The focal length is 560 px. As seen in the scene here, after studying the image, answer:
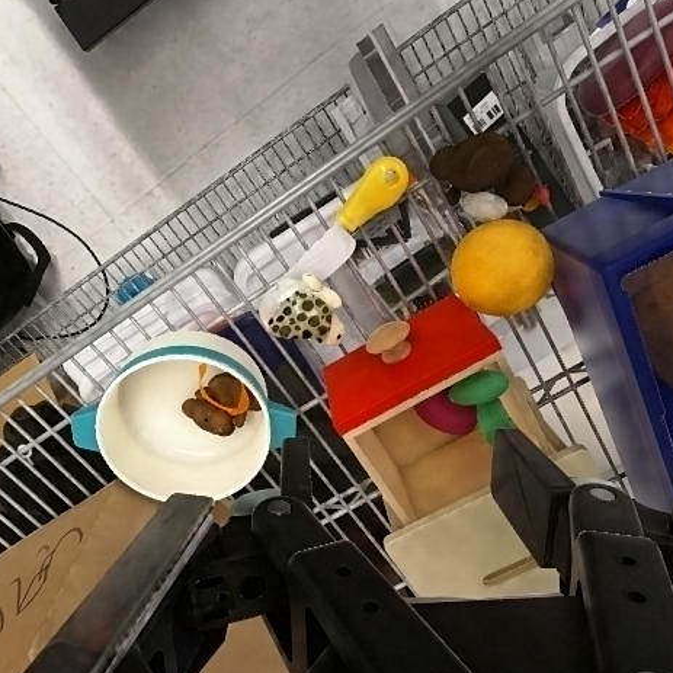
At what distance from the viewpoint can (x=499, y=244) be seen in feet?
1.236

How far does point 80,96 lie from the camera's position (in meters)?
1.011

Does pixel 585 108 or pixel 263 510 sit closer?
pixel 263 510

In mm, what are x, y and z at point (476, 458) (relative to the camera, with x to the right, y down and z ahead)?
(108, 98, 448)

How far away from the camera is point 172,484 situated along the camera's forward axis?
0.428m

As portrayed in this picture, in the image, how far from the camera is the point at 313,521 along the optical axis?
111mm

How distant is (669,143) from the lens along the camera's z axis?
812mm

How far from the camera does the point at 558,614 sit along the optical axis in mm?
90

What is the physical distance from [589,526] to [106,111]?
3.674ft

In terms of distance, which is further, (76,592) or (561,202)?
(561,202)

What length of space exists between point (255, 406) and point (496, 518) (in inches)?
7.48

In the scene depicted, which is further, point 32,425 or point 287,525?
point 32,425

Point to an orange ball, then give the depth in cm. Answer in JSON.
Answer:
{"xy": [486, 259], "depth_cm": 37.8}

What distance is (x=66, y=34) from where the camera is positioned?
975 mm

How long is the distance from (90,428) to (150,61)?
2.754ft

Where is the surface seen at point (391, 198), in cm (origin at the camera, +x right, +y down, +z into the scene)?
(3.5, -9.1, 39.2)

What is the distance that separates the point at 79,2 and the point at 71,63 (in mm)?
136

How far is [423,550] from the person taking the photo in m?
0.392

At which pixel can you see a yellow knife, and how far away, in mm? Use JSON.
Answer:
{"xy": [364, 201], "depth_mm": 393}
